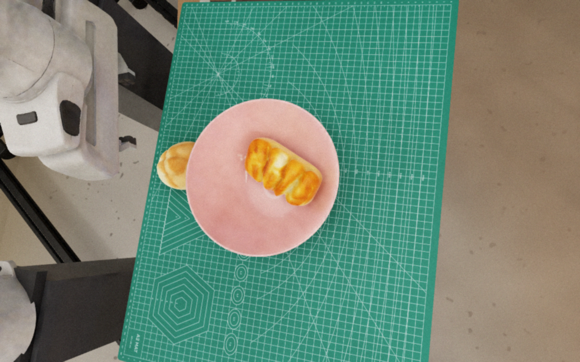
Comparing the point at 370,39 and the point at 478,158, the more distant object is the point at 478,158.
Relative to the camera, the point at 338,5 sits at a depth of 580 mm.
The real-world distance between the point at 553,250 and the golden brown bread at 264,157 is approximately 1083 mm.
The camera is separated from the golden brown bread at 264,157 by 507 mm.
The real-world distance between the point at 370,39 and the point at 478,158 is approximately 845 mm.
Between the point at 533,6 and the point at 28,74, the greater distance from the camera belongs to the point at 533,6.
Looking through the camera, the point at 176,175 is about 553 mm away.
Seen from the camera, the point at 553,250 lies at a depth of 1138 mm.
